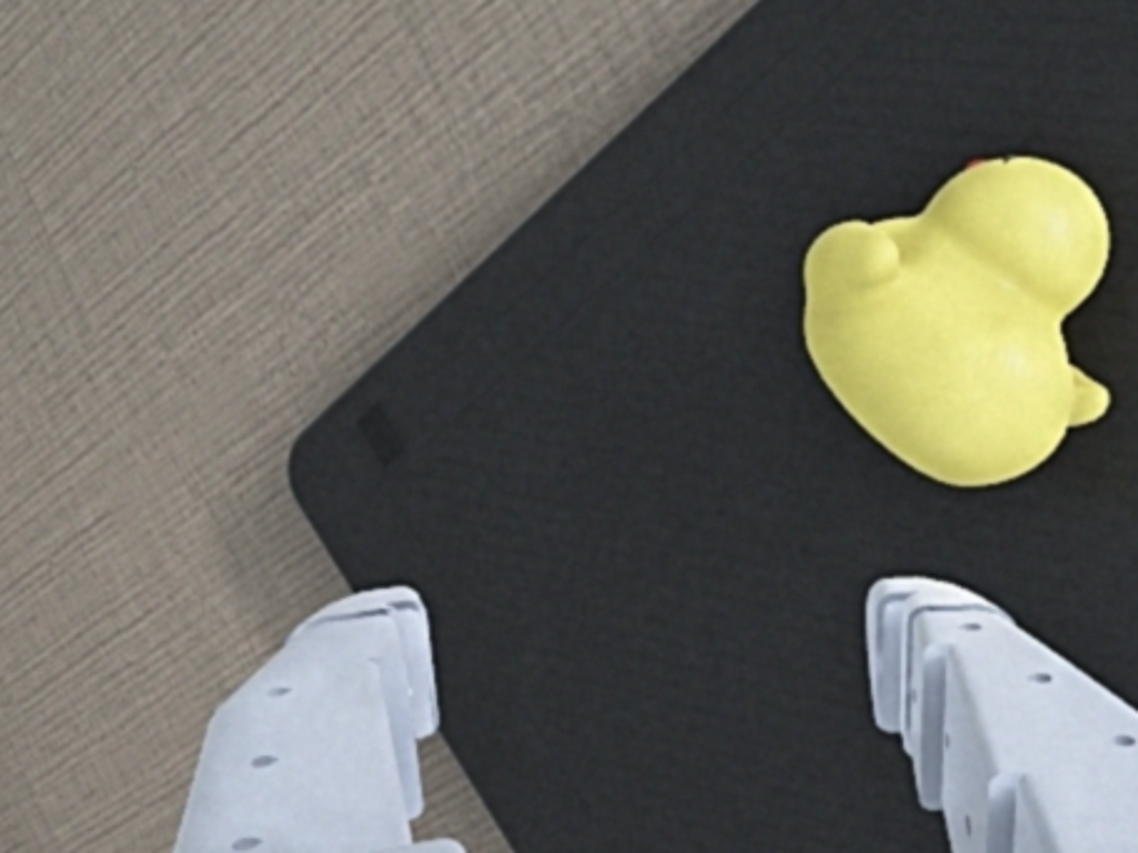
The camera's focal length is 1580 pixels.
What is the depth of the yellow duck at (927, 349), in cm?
15.0
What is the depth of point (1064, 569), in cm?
16.9
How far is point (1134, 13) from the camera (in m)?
0.159
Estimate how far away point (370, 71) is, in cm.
22.3
